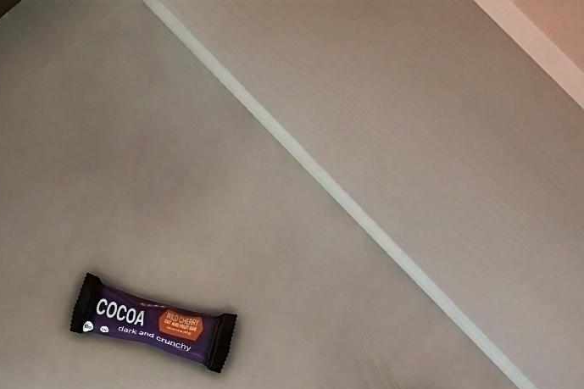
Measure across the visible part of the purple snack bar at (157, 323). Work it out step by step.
Real size ≈ 14.4 cm
Opposite edges: (76, 300), (230, 344)
Apparent size = √((230 − 76)² + (344 − 300)²) = 160 px
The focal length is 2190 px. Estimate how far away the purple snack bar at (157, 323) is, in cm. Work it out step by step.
Distance from the camera = focal length × real size ÷ apparent size = 2190 × 14.4 ÷ 160 = 197.1 cm
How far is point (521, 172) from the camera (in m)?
1.503
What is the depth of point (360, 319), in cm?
199.3
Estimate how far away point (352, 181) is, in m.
1.487
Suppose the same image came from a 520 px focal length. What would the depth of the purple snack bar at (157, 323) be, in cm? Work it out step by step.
Distance from the camera = focal length × real size ÷ apparent size = 520 × 14.4 ÷ 160 = 46.8 cm
